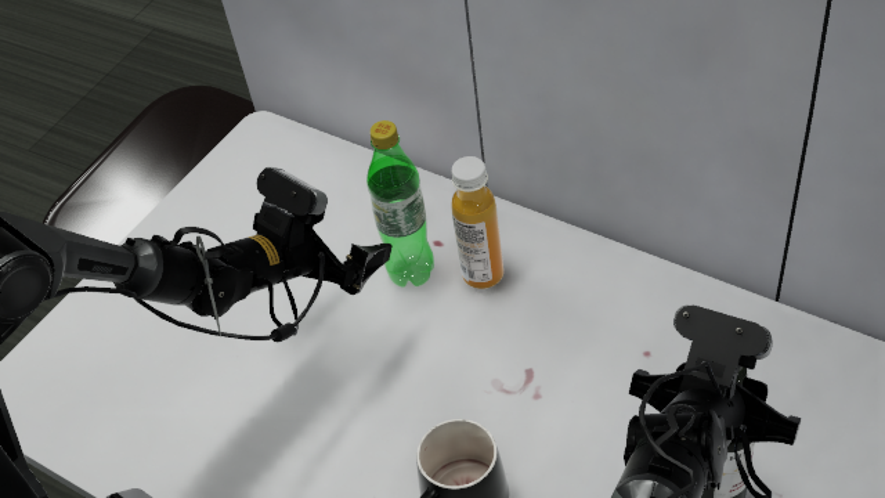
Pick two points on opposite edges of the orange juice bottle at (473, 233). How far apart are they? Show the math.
Actual span ≈ 5.1 cm
Edge pixels: (456, 236), (498, 229)
Span in the image = √((498 − 456)² + (236 − 229)²) = 43 px
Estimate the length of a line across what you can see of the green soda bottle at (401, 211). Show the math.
Actual span ≈ 6.1 cm
Edge pixels: (373, 218), (424, 207)
Span in the image = √((424 − 373)² + (218 − 207)²) = 52 px
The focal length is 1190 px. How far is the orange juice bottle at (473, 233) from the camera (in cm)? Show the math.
Depth = focal length × actual span ÷ span in the image = 1190 × 5.1 ÷ 43 = 141.1 cm
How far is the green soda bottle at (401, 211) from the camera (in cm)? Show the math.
Depth = focal length × actual span ÷ span in the image = 1190 × 6.1 ÷ 52 = 139.6 cm
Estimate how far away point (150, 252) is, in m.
1.10
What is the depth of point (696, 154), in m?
1.31
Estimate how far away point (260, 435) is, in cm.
136.0
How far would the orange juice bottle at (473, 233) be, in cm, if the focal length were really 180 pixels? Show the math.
Depth = focal length × actual span ÷ span in the image = 180 × 5.1 ÷ 43 = 21.3 cm
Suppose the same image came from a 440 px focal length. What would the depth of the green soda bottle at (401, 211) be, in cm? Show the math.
Depth = focal length × actual span ÷ span in the image = 440 × 6.1 ÷ 52 = 51.6 cm
